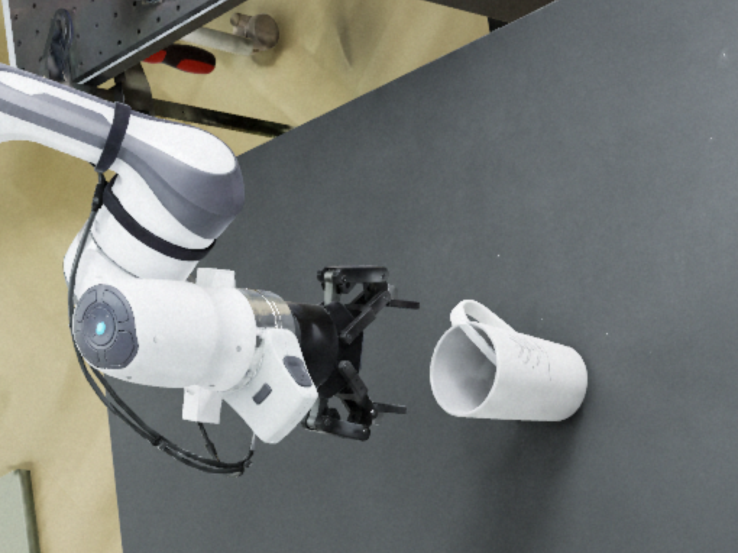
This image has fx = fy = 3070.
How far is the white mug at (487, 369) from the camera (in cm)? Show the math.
Real size ≈ 14.4 cm
Opposite edges: (437, 344), (574, 412)
Size in pixels = √((574 − 437)² + (412 − 344)²) = 153 px
Depth = focal length × real size ÷ size in pixels = 3070 × 14.4 ÷ 153 = 288.9 cm
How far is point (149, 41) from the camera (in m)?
3.05
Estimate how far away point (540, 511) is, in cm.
282.0
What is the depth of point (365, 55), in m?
4.13
